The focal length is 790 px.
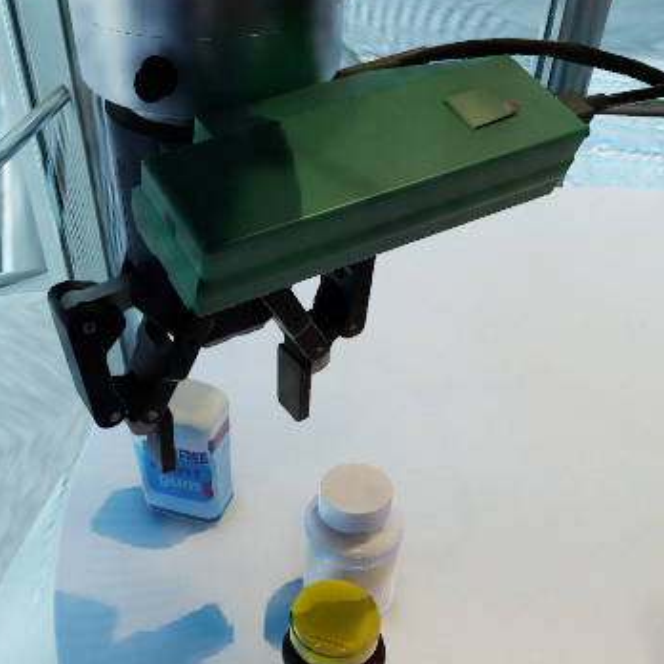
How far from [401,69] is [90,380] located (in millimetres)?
157

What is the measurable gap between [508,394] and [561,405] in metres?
0.04

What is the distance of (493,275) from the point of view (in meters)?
0.79

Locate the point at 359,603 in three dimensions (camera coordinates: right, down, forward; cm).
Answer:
(1.2, 12.3, 34.5)

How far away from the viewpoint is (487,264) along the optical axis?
0.80m

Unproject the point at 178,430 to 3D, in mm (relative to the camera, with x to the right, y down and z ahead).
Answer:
(-94, 60, 467)

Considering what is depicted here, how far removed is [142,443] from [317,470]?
14.0cm

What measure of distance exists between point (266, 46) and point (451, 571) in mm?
356

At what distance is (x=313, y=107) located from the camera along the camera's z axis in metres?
0.24

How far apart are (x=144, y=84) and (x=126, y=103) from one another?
2.0 cm

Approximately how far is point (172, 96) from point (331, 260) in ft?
0.23

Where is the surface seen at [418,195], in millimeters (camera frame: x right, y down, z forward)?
(22, -35, 228)

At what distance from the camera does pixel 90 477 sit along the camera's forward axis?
0.55 m

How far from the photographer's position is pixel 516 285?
77.3 centimetres

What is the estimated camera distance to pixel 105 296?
30.0 cm

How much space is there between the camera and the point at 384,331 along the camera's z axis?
0.71 metres

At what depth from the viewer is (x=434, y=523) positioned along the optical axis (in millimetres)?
528

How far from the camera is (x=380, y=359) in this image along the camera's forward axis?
676 millimetres
